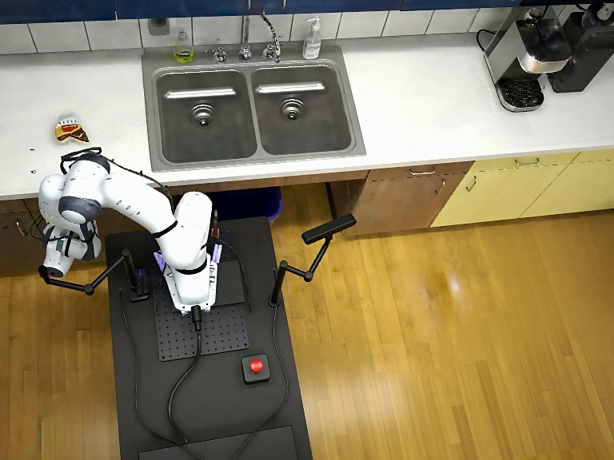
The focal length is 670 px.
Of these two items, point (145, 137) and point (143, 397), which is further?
point (145, 137)

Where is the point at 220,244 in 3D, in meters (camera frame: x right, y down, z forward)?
(-0.317, 0.054, 2.435)

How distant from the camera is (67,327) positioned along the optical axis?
3041 millimetres

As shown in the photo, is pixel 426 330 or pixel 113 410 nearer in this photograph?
pixel 113 410

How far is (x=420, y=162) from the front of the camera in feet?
8.734

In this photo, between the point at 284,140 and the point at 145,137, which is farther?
the point at 284,140

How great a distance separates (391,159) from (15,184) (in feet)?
4.604

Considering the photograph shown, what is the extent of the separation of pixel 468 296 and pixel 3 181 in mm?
2202

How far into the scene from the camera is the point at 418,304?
3.314 meters

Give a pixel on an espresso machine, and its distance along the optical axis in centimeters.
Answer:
[516, 68], 274.1 centimeters

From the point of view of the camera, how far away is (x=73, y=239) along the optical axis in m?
2.203

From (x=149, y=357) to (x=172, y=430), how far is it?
25.5 centimetres

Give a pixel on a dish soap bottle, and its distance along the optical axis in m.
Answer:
(185, 55), 2.646 m

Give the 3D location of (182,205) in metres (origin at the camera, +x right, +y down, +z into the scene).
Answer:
(-0.381, -0.075, 2.037)

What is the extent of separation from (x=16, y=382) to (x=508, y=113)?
2417mm

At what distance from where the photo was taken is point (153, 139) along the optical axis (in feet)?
8.286

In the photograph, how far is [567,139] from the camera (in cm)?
278.9

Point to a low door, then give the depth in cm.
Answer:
(480, 200), 318.1 cm

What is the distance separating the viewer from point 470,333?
3.285 metres

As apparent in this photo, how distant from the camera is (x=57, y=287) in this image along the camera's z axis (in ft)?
10.217
